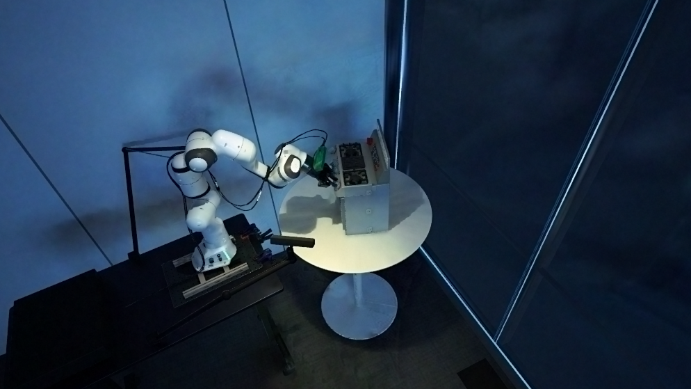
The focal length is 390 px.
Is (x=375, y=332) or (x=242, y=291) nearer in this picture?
(x=242, y=291)

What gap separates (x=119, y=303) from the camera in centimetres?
191.9

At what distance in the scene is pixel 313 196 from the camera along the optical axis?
244.6 centimetres

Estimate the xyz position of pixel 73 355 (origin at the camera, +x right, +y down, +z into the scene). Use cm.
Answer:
(-114.2, 67.7, 163.7)

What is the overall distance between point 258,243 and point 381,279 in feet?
4.497

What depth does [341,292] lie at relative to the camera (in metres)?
3.126

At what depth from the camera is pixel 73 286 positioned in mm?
1898

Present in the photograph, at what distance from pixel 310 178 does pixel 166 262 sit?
995mm

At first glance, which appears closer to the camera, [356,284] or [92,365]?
[92,365]

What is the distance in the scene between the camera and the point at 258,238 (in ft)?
7.325

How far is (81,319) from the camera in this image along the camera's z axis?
1.761m

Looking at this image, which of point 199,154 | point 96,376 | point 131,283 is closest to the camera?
point 199,154

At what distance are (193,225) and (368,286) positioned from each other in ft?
5.827

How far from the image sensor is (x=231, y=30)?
215.8 cm

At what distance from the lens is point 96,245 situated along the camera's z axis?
104.19 inches

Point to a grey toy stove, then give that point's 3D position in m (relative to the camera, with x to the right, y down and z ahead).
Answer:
(360, 166), at (0.080, -0.147, 2.056)

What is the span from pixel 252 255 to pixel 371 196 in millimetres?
708

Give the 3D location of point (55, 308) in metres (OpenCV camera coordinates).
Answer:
(-1.344, 0.530, 1.810)
